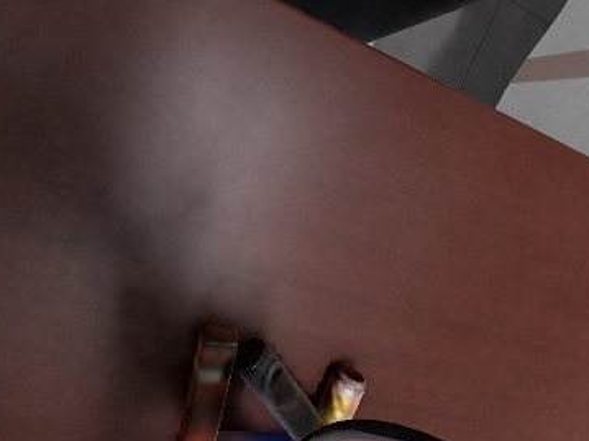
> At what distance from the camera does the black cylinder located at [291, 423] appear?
8.6 inches
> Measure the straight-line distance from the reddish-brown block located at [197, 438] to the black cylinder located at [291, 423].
2.2 inches
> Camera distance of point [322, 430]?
2.4 inches
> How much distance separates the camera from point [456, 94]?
8.7 inches
